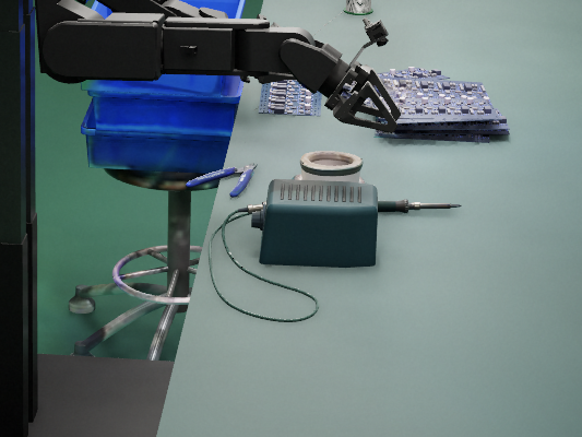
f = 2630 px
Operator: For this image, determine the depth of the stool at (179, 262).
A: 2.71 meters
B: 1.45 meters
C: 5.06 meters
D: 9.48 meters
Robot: C
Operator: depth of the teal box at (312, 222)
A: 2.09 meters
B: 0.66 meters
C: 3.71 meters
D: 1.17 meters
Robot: C
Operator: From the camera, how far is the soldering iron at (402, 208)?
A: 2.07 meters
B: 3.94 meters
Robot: B
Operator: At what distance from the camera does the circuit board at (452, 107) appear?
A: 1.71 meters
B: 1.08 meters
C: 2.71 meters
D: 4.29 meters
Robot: D
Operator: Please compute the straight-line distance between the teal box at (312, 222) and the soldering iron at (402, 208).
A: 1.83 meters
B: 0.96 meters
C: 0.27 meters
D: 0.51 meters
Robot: C
